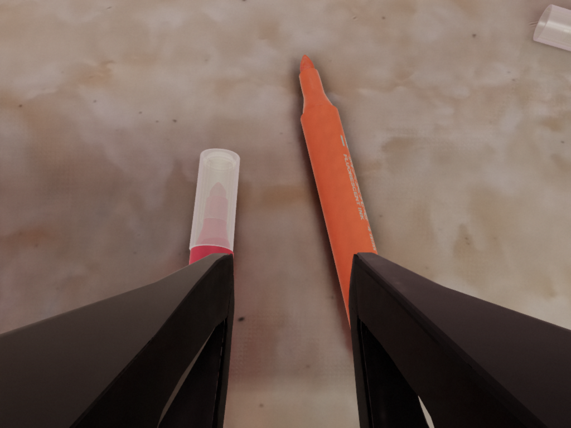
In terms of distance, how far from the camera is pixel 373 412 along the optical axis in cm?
8.2

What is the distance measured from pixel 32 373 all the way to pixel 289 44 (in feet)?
0.65

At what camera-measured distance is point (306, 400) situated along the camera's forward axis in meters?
0.16

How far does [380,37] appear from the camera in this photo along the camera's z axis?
21.7 cm

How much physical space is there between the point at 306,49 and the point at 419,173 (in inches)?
2.86

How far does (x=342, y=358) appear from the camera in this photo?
0.17 meters

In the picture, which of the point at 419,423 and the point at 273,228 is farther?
the point at 273,228

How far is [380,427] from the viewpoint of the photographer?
8.0 centimetres

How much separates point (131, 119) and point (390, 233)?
112 mm

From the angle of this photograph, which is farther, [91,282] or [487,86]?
[487,86]

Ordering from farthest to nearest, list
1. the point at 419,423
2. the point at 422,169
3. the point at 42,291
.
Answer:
the point at 422,169 > the point at 42,291 > the point at 419,423

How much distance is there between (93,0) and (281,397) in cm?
18.6

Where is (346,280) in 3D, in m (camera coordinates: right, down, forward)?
(0.020, 0.022, 0.165)

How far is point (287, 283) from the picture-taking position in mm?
177

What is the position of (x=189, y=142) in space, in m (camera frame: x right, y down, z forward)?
(-0.038, -0.028, 0.196)

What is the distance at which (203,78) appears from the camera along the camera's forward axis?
20.7cm

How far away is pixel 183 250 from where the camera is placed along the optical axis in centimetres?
18.1

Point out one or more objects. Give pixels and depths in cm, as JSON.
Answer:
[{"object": "pen cap", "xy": [218, 197], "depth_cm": 17.2}]
